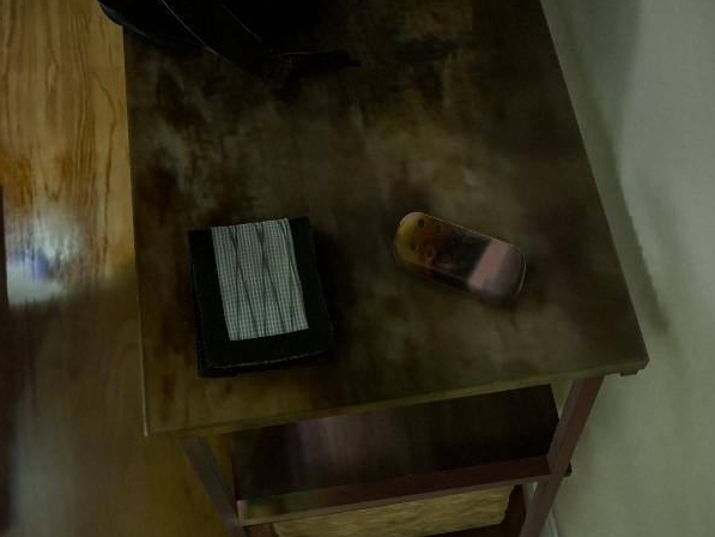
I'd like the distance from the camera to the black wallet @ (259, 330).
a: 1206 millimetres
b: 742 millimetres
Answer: b
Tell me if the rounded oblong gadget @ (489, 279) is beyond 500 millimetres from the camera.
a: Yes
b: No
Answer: a
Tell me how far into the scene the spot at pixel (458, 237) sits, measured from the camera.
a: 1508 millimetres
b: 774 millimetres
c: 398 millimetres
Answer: b
